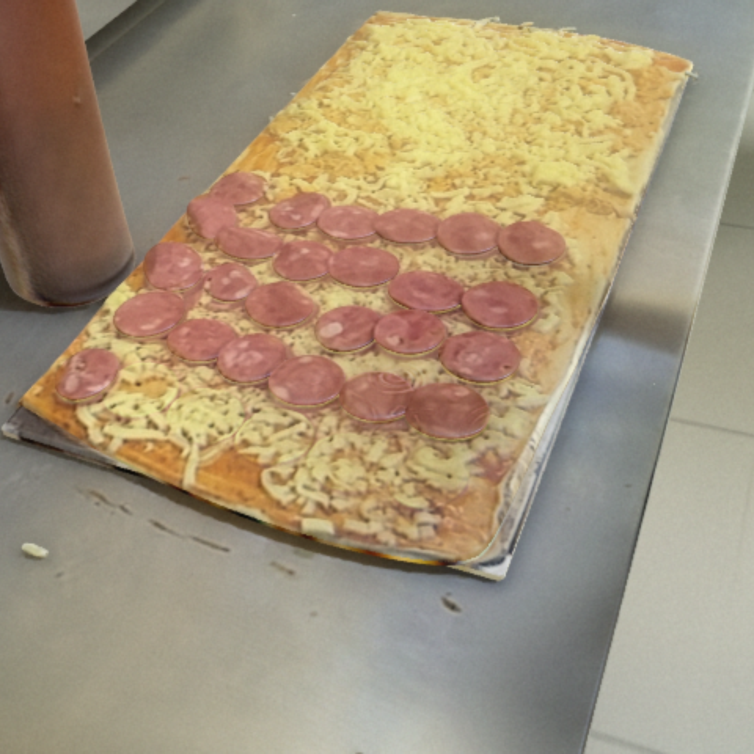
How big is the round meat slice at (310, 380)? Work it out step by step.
True span ≈ 3.6 cm
Edges: (269, 380), (345, 380)
Span in pixels = 345 - 269 = 76 px
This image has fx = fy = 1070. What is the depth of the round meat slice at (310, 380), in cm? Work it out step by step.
Depth = focal length · true span / span in pixels = 1070 · 3.6 / 76 = 50.7 cm
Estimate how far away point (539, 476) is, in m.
0.463
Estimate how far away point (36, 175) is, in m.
0.528
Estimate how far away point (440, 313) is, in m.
0.541
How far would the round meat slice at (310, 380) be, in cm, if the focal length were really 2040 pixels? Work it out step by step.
Depth = focal length · true span / span in pixels = 2040 · 3.6 / 76 = 96.6 cm
